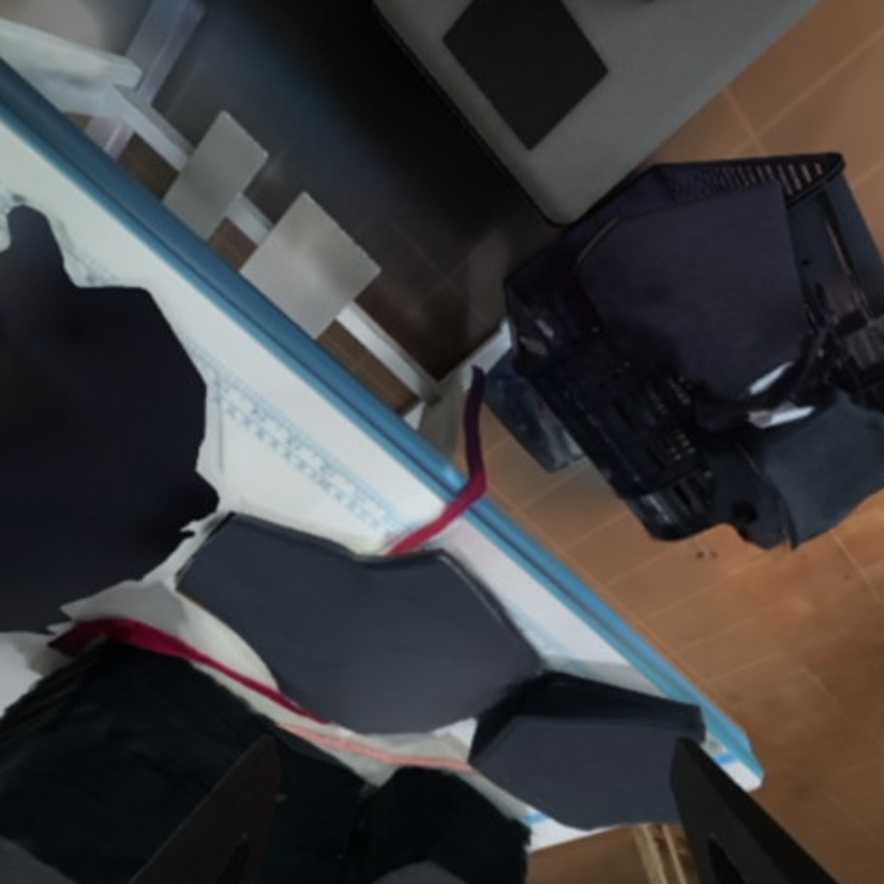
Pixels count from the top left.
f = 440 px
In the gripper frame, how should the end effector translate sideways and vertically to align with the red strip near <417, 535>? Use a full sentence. Aligning the claw with the red strip near <417, 535> in the gripper's frame takes 1.2 inches left and 2.3 inches down.
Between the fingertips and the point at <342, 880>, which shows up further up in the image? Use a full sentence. The fingertips are further up in the image.
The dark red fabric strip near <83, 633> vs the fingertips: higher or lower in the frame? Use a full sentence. The dark red fabric strip near <83, 633> is higher in the frame.
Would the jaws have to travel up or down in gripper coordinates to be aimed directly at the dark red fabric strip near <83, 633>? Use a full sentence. In the gripper's own frame, the vertical direction toward the dark red fabric strip near <83, 633> is down.
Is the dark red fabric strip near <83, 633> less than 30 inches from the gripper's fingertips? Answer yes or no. Yes
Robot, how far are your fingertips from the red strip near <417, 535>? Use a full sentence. Right now, the red strip near <417, 535> is 7.1 inches from the gripper tips.
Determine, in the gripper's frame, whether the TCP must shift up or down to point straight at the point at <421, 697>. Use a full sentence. To aim directly at the point at <421, 697>, the end effector must shift, in its own frame, down.
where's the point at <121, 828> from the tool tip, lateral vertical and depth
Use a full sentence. Getting the fingertips onto the point at <121, 828> requires moving 8.6 inches left, 9.3 inches down and 4.8 inches forward.
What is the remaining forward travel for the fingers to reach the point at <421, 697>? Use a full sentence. The forward offset of the point at <421, 697> from the gripper's fingertips along the gripper's axis is 7.6 inches.
